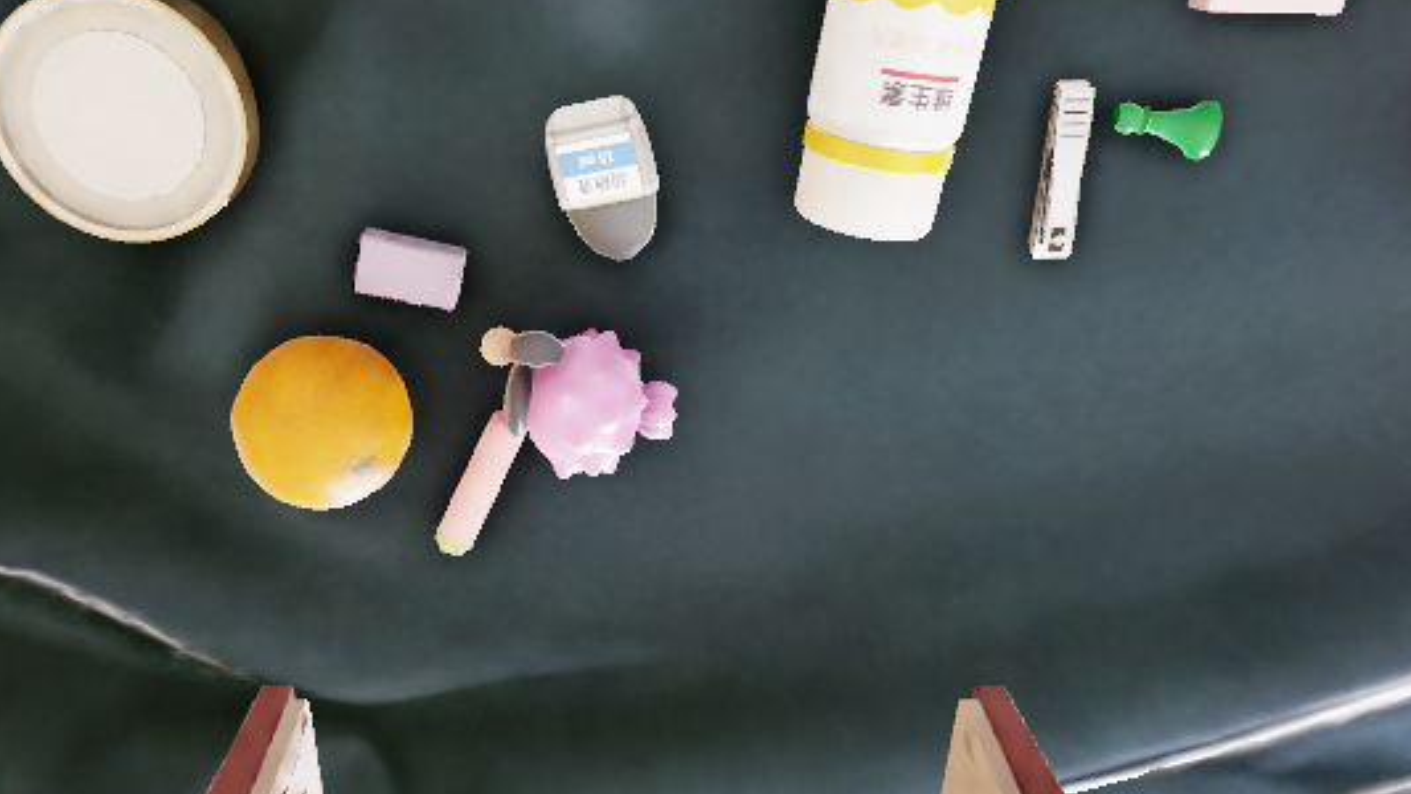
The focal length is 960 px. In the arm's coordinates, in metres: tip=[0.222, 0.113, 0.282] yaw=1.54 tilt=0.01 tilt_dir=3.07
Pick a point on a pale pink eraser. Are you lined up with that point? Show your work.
Pale pink eraser: pixel (440, 273)
Going straight down, the gripper lands at: (621, 245)
Error right in the image ≈ -0.056 m
Error up in the image ≈ -0.011 m
Image right, in the arm's axes = (cos(yaw), sin(yaw)) = (cos(1.54), sin(1.54)) = (0.031, 1.000)
Image up, in the arm's axes = (-sin(yaw), cos(yaw)) = (-1.000, 0.031)
Move = error right × image right + error up × image up = -0.056 × (0.031, 1.000) + (-0.011) × (-1.000, 0.031) = (0.009, -0.056) m
Target = tip + move = (0.222, 0.113) + (0.009, -0.056) = (0.231, 0.057) m
Distance to move = √(0.009² + (-0.056)²) = 0.057 m
Lined up (within 0.02 m)? 0.057 ≥ 0.02, so no
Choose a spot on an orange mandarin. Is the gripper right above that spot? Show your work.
Orange mandarin: pixel (337, 448)
Going straight down, the gripper lands at: (621, 245)
Error right in the image ≈ -0.082 m
Error up in the image ≈ -0.052 m
Image right, in the arm's axes = (cos(yaw), sin(yaw)) = (cos(1.54), sin(1.54)) = (0.031, 1.000)
Image up, in the arm's axes = (-sin(yaw), cos(yaw)) = (-1.000, 0.031)
Move = error right × image right + error up × image up = -0.082 × (0.031, 1.000) + (-0.052) × (-1.000, 0.031) = (0.049, -0.084) m
Target = tip + move = (0.222, 0.113) + (0.049, -0.084) = (0.271, 0.029) m
Distance to move = √(0.049² + (-0.084)²) = 0.097 m
Lined up (within 0.02 m)? 0.097 ≥ 0.02, so no
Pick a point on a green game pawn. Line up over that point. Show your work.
Green game pawn: pixel (1182, 131)
Going straight down, the gripper lands at: (621, 245)
Error right in the image ≈ 0.162 m
Error up in the image ≈ 0.035 m
Image right, in the arm's axes = (cos(yaw), sin(yaw)) = (cos(1.54), sin(1.54)) = (0.031, 1.000)
Image up, in the arm's axes = (-sin(yaw), cos(yaw)) = (-1.000, 0.031)
Move = error right × image right + error up × image up = 0.162 × (0.031, 1.000) + 0.035 × (-1.000, 0.031) = (-0.030, 0.163) m
Target = tip + move = (0.222, 0.113) + (-0.030, 0.163) = (0.192, 0.276) m
Distance to move = √((-0.030)² + 0.163²) = 0.166 m
Lined up before the move (within 0.02 m)? 0.166 ≥ 0.02, so no
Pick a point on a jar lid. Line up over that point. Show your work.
Jar lid: pixel (72, 67)
Going straight down, the gripper lands at: (621, 245)
Error right in the image ≈ -0.153 m
Error up in the image ≈ 0.054 m
Image right, in the arm's axes = (cos(yaw), sin(yaw)) = (cos(1.54), sin(1.54)) = (0.031, 1.000)
Image up, in the arm's axes = (-sin(yaw), cos(yaw)) = (-1.000, 0.031)
Move = error right × image right + error up × image up = -0.153 × (0.031, 1.000) + 0.054 × (-1.000, 0.031) = (-0.059, -0.151) m
Target = tip + move = (0.222, 0.113) + (-0.059, -0.151) = (0.163, -0.038) m
Distance to move = √((-0.059)² + (-0.151)²) = 0.162 m
Lined up before the move (within 0.02 m)? 0.162 ≥ 0.02, so no
